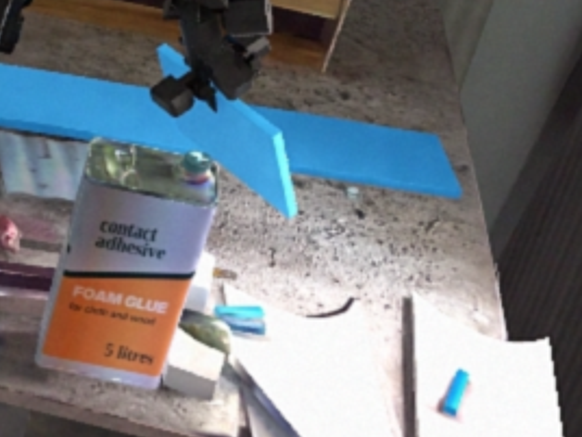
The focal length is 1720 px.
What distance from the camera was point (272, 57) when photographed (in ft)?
10.563

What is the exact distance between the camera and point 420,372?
2.489 meters

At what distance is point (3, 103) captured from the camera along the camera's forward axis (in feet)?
9.177

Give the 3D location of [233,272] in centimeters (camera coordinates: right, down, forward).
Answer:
(-8.7, 8.2, 259.4)

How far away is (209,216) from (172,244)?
63 mm

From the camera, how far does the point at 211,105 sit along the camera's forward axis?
2.557 metres

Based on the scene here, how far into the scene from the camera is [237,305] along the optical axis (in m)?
2.507

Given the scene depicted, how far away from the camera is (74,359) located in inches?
89.52

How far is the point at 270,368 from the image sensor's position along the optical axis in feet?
7.847

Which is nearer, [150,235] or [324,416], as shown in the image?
[150,235]

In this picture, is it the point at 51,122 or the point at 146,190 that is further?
the point at 51,122

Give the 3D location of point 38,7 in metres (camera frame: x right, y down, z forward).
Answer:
(-0.457, -0.380, 3.125)

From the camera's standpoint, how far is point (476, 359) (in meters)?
2.562

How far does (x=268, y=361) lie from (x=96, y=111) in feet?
2.153

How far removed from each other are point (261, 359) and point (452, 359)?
0.314 m

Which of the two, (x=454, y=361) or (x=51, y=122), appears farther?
(x=51, y=122)

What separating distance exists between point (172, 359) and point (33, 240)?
1.131 ft
